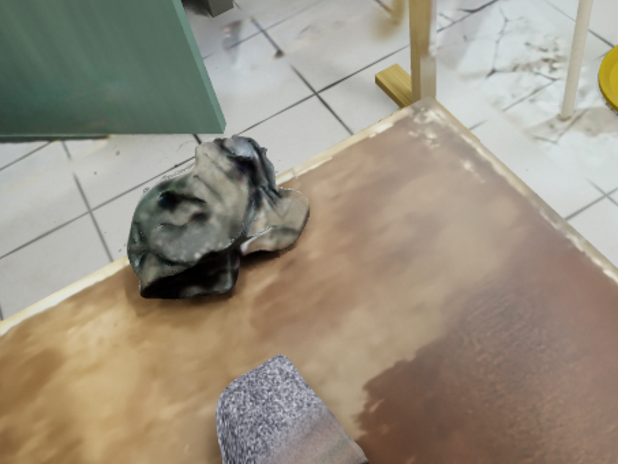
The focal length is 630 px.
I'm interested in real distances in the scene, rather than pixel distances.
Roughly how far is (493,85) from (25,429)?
1313 mm

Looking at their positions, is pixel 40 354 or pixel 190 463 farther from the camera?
pixel 40 354

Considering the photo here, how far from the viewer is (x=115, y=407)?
0.430 m

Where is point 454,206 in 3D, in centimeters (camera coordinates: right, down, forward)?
(11.0, -1.9, 47.9)

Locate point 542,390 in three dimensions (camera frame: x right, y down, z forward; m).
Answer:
(0.143, 0.098, 0.393)

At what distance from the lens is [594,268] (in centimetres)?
43.4

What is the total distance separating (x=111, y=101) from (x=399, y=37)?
73.9 centimetres

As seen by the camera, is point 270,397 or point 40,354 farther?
point 40,354

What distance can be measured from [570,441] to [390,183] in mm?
223

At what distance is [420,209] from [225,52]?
1.347m

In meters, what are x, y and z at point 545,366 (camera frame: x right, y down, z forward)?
(0.148, 0.084, 0.401)

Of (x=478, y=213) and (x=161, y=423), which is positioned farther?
(x=478, y=213)

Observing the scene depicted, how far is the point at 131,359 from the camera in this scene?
44.9 centimetres

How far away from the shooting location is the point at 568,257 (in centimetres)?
44.1

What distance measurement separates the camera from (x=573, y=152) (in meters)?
1.339

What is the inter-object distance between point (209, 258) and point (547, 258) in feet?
0.772

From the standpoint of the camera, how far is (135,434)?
1.368ft

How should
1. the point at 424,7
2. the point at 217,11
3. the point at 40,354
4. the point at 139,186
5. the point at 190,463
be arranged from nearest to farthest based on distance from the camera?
1. the point at 190,463
2. the point at 40,354
3. the point at 424,7
4. the point at 139,186
5. the point at 217,11

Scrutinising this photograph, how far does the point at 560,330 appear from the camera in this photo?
0.413m

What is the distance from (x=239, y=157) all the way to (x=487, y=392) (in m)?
0.243

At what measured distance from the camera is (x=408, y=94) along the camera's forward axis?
146.7 centimetres

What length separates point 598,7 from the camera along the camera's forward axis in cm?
157.5

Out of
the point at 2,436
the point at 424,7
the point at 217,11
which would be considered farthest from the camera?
the point at 217,11
